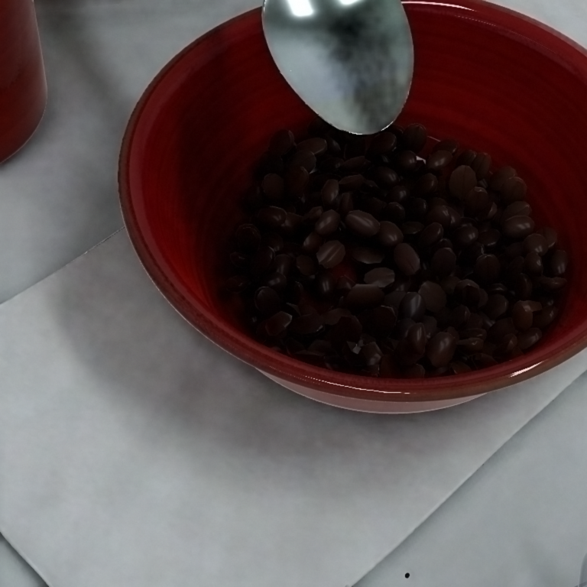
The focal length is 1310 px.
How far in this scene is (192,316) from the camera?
0.359m

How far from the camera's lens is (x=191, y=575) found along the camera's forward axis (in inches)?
14.68

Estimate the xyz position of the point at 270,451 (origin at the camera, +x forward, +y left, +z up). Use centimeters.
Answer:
(39.8, 0.7, -4.8)

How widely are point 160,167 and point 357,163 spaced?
73 mm

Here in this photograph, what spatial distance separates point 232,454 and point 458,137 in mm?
143

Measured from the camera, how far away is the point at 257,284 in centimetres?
41.9

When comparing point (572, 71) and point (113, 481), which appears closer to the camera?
point (113, 481)

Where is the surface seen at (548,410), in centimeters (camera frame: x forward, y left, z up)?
(41.3, -8.0, -3.7)

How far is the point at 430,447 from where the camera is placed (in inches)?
15.73

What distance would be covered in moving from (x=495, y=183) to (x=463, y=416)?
86 millimetres

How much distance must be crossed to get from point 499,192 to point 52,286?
0.154m

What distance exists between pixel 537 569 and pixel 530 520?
15 millimetres

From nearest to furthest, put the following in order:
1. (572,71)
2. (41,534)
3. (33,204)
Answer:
(41,534)
(572,71)
(33,204)

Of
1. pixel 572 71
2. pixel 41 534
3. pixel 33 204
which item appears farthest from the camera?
pixel 33 204

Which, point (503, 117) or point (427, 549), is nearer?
point (427, 549)

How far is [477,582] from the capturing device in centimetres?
37.8

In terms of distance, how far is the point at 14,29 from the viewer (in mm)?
433

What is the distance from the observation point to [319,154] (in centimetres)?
44.6

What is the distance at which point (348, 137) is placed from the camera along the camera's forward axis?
452 millimetres

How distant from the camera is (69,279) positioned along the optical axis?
43.5 centimetres

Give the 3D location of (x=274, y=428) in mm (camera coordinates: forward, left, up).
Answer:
(403, 6, -41)

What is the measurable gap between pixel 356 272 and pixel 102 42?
0.494ft

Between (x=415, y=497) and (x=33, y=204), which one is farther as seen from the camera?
(x=33, y=204)
